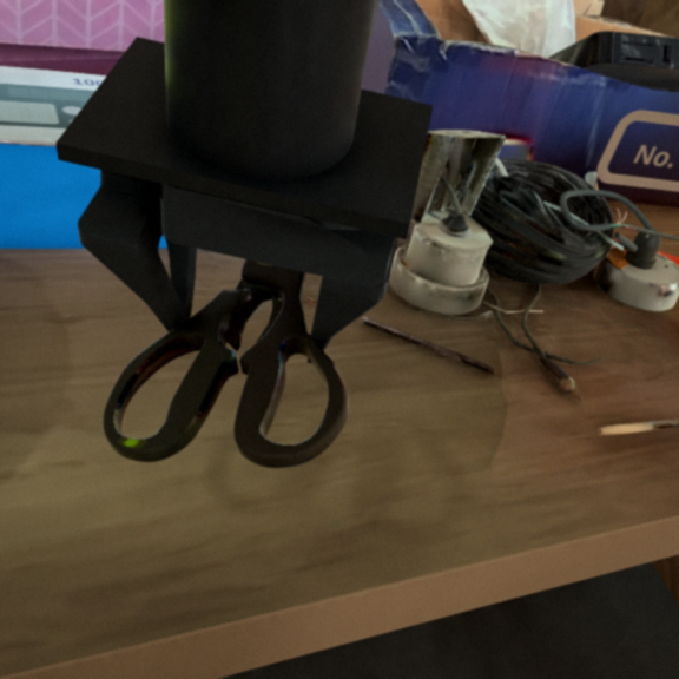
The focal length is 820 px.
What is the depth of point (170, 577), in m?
0.278
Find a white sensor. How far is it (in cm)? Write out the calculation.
Location: (429, 258)
Edge pixels: (430, 312), (475, 131)
Size in the image = sqrt((475 - 430)**2 + (312 - 131)**2) = 187 px
Physical size ~ 10.2 cm
Distance = focal length * physical size / size in the image = 820 * 10.2 / 187 = 44.7 cm
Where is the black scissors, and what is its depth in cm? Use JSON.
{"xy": [200, 337], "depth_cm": 30.5}
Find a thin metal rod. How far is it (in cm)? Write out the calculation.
Location: (455, 354)
Edge pixels: (362, 319), (496, 371)
Size in the image = sqrt((496 - 362)**2 + (371 - 319)**2) = 144 px
Physical size ~ 7.6 cm
Distance = focal length * physical size / size in the image = 820 * 7.6 / 144 = 43.3 cm
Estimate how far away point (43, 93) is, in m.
0.443
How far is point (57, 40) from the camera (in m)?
0.551
